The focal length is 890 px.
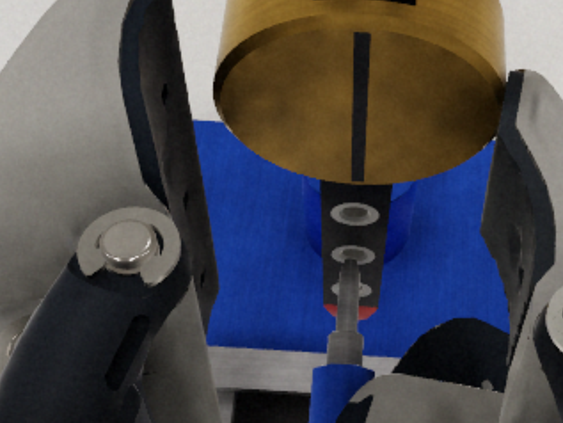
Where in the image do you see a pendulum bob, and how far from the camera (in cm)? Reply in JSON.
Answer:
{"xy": [448, 95], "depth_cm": 11.5}

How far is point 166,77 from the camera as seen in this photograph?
10.0 centimetres

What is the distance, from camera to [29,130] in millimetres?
84

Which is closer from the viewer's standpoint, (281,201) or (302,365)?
(302,365)

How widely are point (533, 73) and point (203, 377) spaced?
2.24 inches

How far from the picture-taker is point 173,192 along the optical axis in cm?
10.6

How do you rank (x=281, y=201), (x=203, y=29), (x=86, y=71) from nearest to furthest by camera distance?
(x=86, y=71)
(x=281, y=201)
(x=203, y=29)

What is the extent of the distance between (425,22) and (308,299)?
0.190m

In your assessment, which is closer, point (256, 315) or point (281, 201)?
point (256, 315)

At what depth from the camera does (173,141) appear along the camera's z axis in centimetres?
10.5

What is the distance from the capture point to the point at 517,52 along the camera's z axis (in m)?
0.350

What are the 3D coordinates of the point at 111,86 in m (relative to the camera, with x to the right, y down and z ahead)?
(-0.016, -0.012, 0.085)

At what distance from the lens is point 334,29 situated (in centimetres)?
10.5

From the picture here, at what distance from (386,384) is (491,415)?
0.020 meters

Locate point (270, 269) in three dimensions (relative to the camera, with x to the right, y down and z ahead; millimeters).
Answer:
(-3, 19, 294)

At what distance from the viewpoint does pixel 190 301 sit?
0.280 ft

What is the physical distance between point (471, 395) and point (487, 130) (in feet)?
0.149

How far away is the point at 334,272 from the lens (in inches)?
7.09
